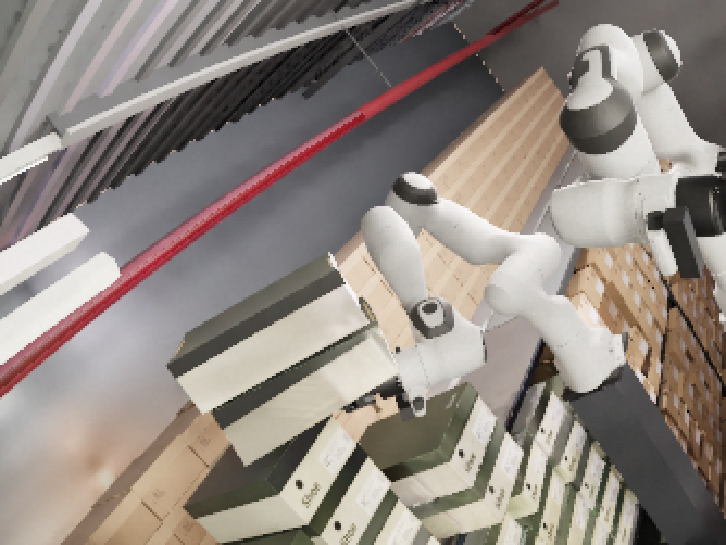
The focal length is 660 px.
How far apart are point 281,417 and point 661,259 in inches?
28.30

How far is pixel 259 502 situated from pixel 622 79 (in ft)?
3.10

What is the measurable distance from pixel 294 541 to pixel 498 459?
563mm

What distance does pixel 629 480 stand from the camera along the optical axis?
164.1 cm

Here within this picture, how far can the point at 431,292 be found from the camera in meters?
2.61

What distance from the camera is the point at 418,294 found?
1.46 m

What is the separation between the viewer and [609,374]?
1.55 metres

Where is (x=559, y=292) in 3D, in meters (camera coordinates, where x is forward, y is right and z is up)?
(2.295, 0.703, -0.066)

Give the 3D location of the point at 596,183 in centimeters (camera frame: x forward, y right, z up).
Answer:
(78.7, 29.0, 11.5)

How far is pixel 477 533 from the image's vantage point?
1551 millimetres

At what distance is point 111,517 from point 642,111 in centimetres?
144.0

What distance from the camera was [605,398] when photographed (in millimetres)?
1552

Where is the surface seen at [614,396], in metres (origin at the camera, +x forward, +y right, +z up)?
(1.537, 0.622, -0.304)

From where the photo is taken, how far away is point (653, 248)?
690 mm

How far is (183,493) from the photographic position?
5.051 ft

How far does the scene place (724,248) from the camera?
4.112 ft

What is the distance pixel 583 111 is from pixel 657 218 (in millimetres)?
162
